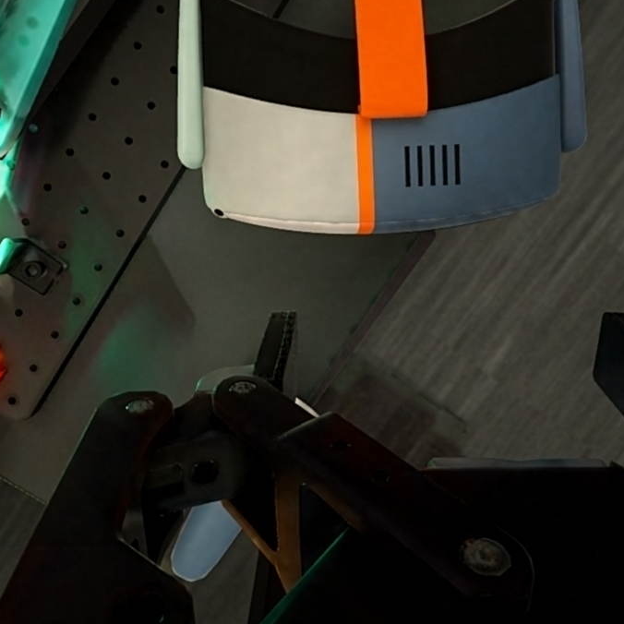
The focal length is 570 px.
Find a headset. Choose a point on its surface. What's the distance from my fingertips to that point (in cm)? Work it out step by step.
Where the fingertips would meet: pixel (440, 325), depth ≈ 17.0 cm
Headset: pixel (443, 115), depth ≈ 22.5 cm
Ahead = object depth − fingertip depth = 22.5 − 17.0 = 5.5 cm
Right of the fingertips ≈ 1.1 cm
Down from the fingertips ≈ -7.7 cm
Total distance = √(ahead² + right² + down²) = √(5.5² + 1.1² + (-7.7)²) = 9.5 cm
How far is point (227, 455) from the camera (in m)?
0.108
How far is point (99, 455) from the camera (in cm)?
9.2
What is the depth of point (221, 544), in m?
0.355
